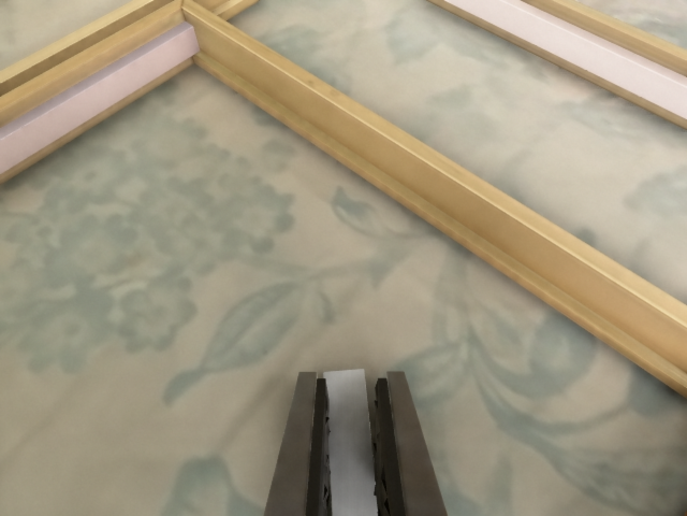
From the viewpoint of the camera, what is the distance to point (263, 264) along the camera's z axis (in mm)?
147

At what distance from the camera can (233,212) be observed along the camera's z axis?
6.15 inches

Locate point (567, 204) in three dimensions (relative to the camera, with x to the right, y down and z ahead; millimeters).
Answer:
(72, -17, 158)

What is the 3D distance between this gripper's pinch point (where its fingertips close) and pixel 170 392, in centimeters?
4.9

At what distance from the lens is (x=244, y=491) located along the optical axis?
11.5 cm

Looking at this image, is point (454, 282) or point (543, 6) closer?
point (454, 282)

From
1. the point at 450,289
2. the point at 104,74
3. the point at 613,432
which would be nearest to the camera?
the point at 613,432

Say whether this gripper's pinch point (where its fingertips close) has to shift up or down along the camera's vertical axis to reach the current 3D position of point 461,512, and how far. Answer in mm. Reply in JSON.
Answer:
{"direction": "down", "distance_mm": 21}

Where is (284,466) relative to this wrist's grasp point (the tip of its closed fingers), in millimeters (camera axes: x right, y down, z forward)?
(-12, -2, -30)

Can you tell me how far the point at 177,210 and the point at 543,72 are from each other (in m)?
0.145

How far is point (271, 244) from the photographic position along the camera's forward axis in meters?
0.150

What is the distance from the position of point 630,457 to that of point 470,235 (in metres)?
0.068

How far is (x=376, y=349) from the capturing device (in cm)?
13.3

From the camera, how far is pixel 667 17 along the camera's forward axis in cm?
20.9

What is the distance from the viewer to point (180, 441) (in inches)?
4.77

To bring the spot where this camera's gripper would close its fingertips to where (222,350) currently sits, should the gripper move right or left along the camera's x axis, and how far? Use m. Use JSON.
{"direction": "left", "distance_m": 0.034}

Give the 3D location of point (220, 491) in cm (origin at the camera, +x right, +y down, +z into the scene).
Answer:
(-2.9, 5.4, 11.5)

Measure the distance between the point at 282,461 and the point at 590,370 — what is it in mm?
89

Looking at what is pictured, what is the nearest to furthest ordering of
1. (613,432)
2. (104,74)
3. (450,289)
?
1. (613,432)
2. (450,289)
3. (104,74)

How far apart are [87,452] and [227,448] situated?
0.034 meters

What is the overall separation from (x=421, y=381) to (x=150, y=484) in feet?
0.230

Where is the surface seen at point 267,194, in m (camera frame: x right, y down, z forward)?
(-0.025, -0.021, 0.160)

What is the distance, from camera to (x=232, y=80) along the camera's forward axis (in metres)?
0.179

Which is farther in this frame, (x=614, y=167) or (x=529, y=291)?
(x=614, y=167)

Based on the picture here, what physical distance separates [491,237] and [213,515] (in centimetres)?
10.1

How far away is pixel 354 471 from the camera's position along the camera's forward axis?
113 millimetres

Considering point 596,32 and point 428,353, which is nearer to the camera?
point 428,353
